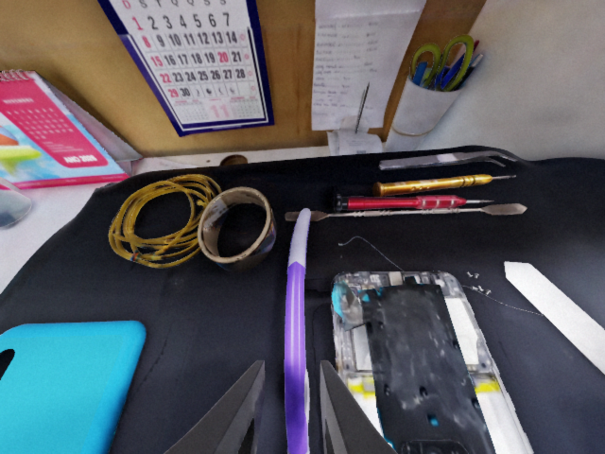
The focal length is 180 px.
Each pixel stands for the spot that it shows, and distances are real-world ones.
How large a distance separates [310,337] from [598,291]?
0.161 m

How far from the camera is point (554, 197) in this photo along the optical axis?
0.421 feet

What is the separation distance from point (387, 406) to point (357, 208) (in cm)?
9.7

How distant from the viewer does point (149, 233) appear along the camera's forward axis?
12.0 centimetres

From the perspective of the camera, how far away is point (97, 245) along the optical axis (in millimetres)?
116

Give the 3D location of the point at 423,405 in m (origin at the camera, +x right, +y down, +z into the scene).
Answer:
(0.046, 0.069, 0.068)

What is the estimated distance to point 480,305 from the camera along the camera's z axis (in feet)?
0.310

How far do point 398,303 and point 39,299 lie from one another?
0.641 ft

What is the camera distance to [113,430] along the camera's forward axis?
0.073 m

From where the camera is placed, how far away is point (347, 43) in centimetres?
24.8

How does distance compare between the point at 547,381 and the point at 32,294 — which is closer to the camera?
the point at 547,381

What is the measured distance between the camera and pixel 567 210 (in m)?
0.122

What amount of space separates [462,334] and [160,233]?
7.12 inches

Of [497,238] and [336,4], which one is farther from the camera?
[336,4]

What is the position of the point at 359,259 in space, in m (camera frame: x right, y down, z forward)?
(0.035, 0.020, 0.108)

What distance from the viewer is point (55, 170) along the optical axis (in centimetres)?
32.0

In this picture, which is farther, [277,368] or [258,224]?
[258,224]
